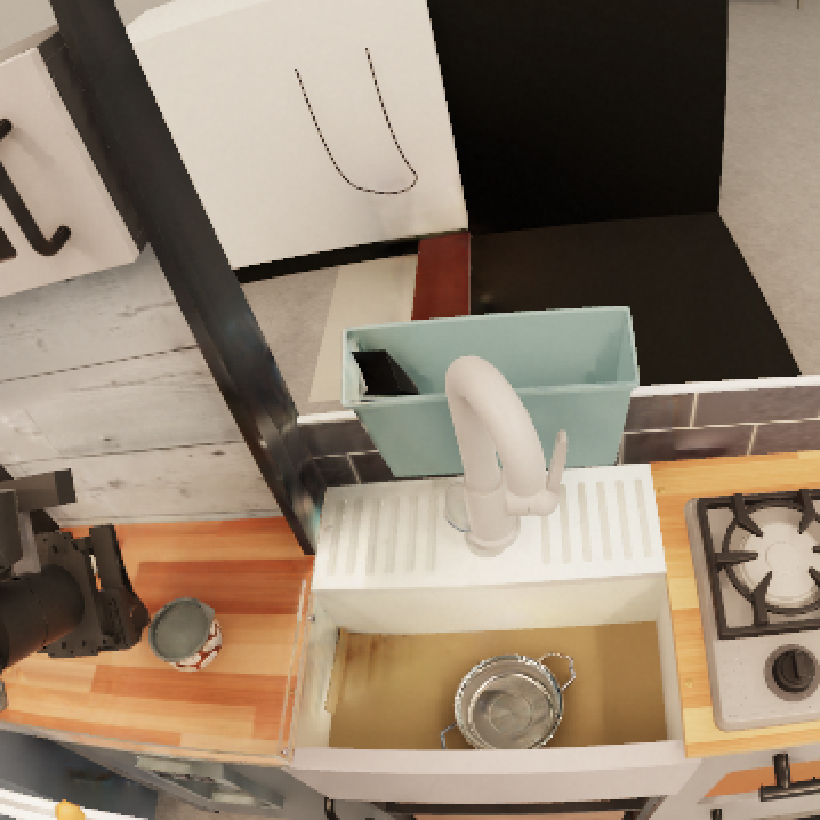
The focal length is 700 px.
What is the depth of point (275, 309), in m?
1.780
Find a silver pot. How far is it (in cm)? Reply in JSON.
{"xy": [528, 688], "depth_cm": 63.0}
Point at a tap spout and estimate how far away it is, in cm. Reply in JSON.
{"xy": [480, 425], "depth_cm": 48.9}
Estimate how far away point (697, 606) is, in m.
0.541
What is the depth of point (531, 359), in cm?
54.3
